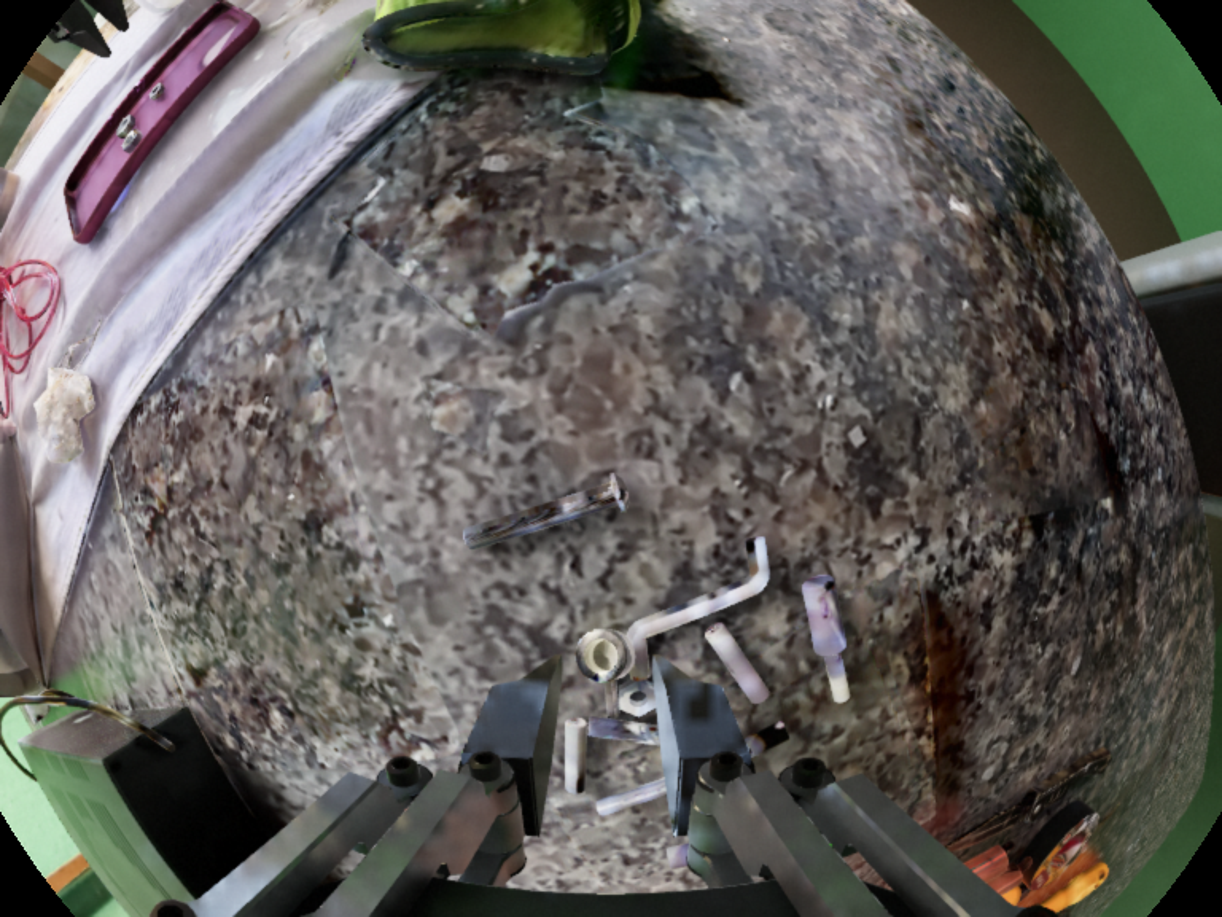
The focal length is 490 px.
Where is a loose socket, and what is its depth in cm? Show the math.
Pixel: (600, 655)
Endpoints: (575, 655), (634, 655)
Apparent span = 634 - 575 = 59 px
True span ~ 1.7 cm
Depth = focal length * true span / apparent span = 490 * 1.7 / 59 = 14.1 cm
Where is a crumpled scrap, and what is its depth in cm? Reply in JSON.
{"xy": [64, 437], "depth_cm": 12.6}
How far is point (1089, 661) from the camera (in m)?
0.147
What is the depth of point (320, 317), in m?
0.143
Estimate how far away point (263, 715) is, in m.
0.146
